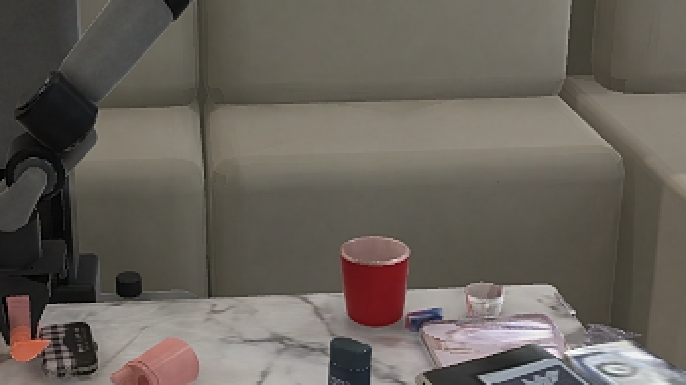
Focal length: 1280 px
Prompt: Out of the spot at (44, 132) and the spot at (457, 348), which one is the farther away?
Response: the spot at (457, 348)

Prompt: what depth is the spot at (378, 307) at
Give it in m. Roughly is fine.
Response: 1.4 meters

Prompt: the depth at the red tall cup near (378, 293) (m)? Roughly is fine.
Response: 1.4 meters

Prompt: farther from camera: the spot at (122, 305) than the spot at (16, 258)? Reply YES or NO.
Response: YES

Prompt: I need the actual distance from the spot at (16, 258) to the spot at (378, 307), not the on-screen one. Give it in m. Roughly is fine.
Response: 0.4 meters

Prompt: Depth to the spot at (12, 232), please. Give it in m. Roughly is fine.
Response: 1.2 meters

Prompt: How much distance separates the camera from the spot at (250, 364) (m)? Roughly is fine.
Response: 1.4 meters

